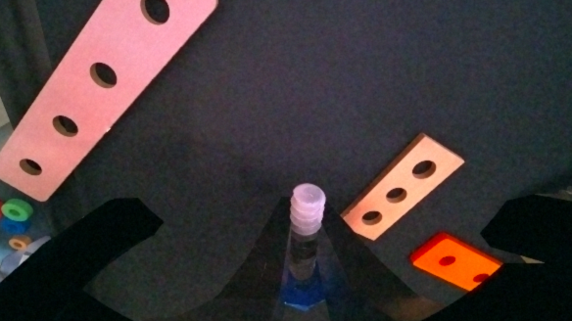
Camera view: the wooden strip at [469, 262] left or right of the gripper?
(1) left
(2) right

2

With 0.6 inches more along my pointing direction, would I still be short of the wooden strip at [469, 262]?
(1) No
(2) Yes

2

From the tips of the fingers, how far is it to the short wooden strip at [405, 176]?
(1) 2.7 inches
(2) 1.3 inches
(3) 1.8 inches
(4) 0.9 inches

1

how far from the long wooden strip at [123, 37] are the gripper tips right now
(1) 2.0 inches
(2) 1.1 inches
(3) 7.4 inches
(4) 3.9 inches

4

